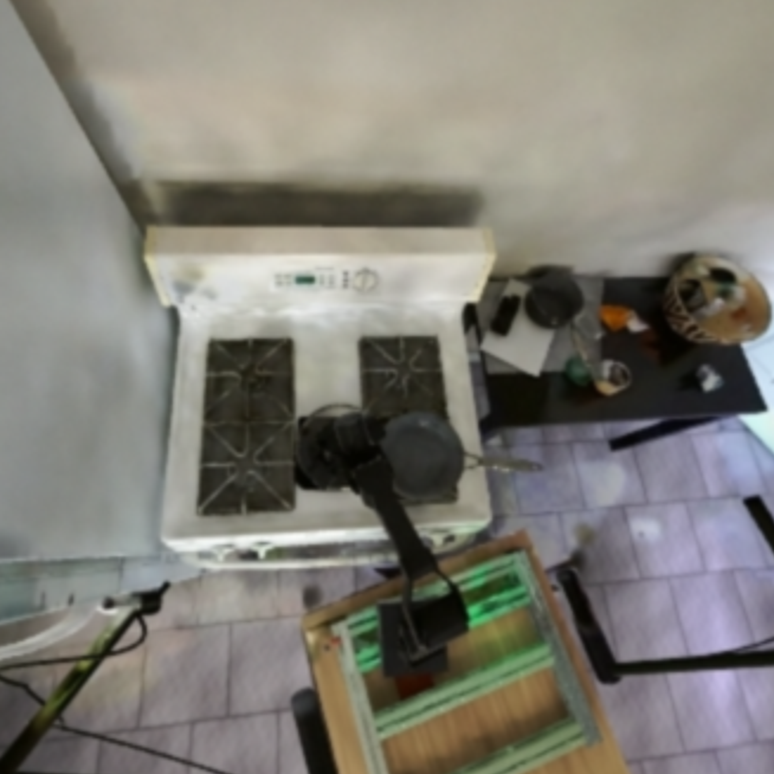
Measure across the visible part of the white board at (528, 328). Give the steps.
Actual size ~ 20.6 cm
Opposite edges: (494, 314), (551, 339)
Size in pixels = sqrt((551 - 494)**2 + (339 - 314)**2) = 62 px
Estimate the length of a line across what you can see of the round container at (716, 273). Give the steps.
Actual size ~ 32.9 cm
Opposite edges: (665, 299), (769, 299)
Size in pixels = 769 - 665 = 104 px
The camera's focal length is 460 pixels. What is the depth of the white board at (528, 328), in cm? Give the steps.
Depth = focal length * actual size / size in pixels = 460 * 20.6 / 62 = 152.8 cm
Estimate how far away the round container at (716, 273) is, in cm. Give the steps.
Depth = focal length * actual size / size in pixels = 460 * 32.9 / 104 = 145.5 cm
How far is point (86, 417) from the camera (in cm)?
75.8
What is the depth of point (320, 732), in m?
0.997
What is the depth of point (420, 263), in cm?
103.6
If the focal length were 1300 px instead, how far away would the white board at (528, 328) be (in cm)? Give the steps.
Depth = focal length * actual size / size in pixels = 1300 * 20.6 / 62 = 431.9 cm
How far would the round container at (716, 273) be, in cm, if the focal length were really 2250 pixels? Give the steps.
Depth = focal length * actual size / size in pixels = 2250 * 32.9 / 104 = 711.8 cm
